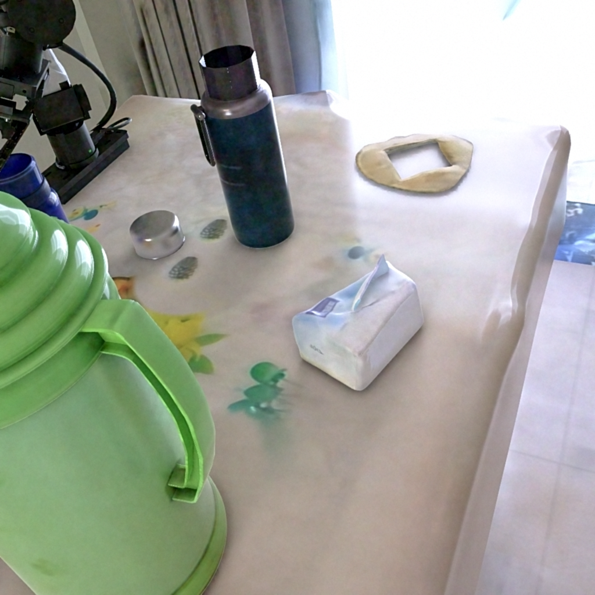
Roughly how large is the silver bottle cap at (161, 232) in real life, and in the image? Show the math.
True size ≈ 6.9 cm
Endpoints: (133, 243), (180, 225)
Apparent size = sqrt((180 - 133)^2 + (243 - 225)^2) = 50 px
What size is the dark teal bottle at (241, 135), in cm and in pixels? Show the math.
True size ≈ 25.1 cm
Endpoints: (215, 48), (275, 245)
Apparent size = sqrt((275 - 215)^2 + (245 - 48)^2) = 206 px
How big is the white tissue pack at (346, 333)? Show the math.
True size ≈ 13.5 cm
Endpoints: (316, 367), (401, 272)
Apparent size = sqrt((401 - 316)^2 + (367 - 272)^2) = 127 px
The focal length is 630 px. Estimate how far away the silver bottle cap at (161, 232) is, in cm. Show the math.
Distance = focal length * true size / apparent size = 630 * 6.9 / 50 = 86.9 cm
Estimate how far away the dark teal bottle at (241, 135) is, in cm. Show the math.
Distance = focal length * true size / apparent size = 630 * 25.1 / 206 = 76.8 cm
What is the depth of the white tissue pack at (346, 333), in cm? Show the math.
Distance = focal length * true size / apparent size = 630 * 13.5 / 127 = 67.0 cm
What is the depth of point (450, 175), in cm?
89.3
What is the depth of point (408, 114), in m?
1.06
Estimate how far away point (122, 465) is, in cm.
39.9
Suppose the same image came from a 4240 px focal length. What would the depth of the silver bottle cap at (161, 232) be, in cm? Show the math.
Distance = focal length * true size / apparent size = 4240 * 6.9 / 50 = 585.1 cm
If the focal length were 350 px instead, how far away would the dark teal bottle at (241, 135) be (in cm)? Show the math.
Distance = focal length * true size / apparent size = 350 * 25.1 / 206 = 42.6 cm
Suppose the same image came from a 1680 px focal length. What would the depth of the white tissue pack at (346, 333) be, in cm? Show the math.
Distance = focal length * true size / apparent size = 1680 * 13.5 / 127 = 178.6 cm
